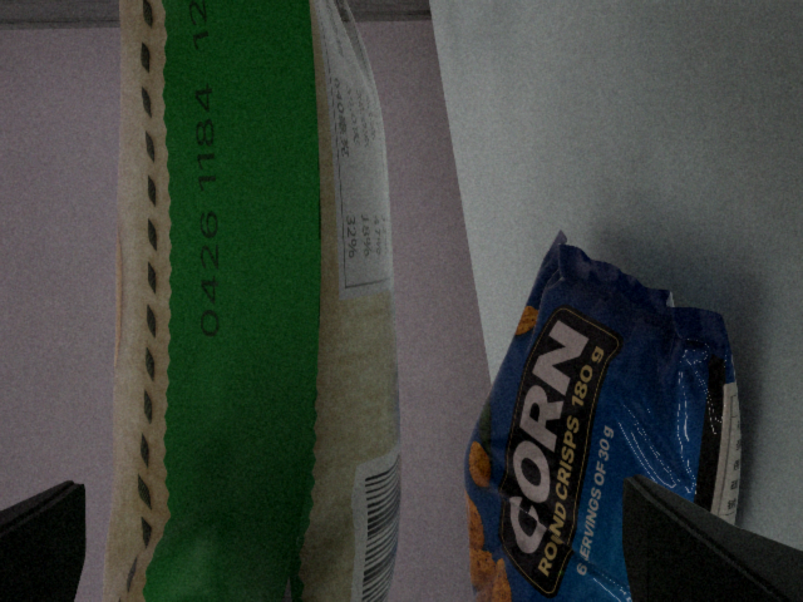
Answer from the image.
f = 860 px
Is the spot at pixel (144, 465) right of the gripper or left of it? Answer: left
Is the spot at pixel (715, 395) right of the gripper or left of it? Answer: right
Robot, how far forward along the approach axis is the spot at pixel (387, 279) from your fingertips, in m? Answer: 0.032 m
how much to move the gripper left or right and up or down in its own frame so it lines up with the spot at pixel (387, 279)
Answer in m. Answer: right 0.004 m, up 0.042 m
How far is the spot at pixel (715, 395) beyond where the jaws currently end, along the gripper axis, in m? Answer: 0.222 m
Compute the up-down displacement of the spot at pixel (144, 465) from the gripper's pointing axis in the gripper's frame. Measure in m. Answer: up 0.012 m
